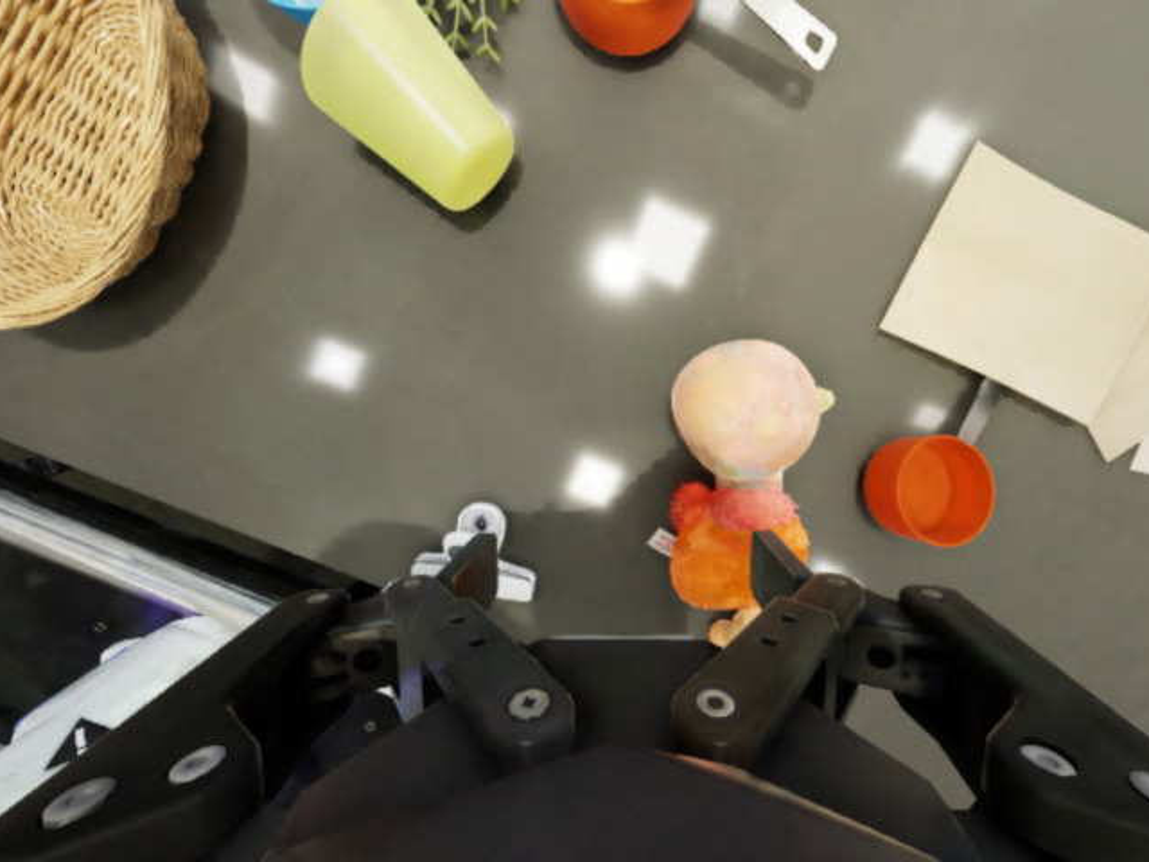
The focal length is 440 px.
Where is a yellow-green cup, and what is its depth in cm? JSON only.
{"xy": [385, 85], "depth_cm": 21.1}
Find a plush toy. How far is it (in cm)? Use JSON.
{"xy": [754, 419], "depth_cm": 23.6}
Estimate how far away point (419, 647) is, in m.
0.079
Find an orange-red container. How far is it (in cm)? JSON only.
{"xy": [959, 494], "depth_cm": 30.7}
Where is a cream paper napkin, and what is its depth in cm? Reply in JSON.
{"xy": [995, 239], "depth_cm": 28.8}
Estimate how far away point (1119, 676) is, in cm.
35.6
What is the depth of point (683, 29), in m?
0.267
